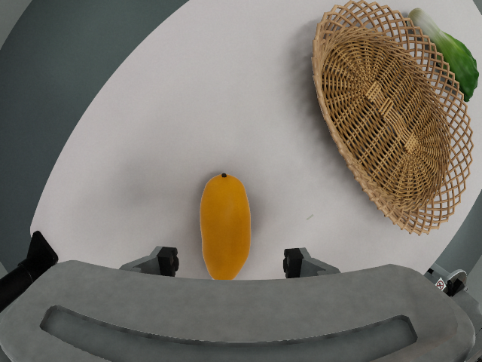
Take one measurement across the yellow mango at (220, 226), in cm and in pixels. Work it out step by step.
True size ≈ 5.1 cm
Edges: (200, 226), (250, 226)
Apparent size = 250 - 200 = 50 px
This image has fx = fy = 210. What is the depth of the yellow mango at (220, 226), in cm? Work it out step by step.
Depth = focal length · true size / apparent size = 210 · 5.1 / 50 = 21.4 cm
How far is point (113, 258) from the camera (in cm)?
25.6
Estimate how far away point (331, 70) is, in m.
0.209
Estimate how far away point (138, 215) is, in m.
0.244
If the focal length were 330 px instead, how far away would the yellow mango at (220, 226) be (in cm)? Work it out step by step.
Depth = focal length · true size / apparent size = 330 · 5.1 / 50 = 33.7 cm
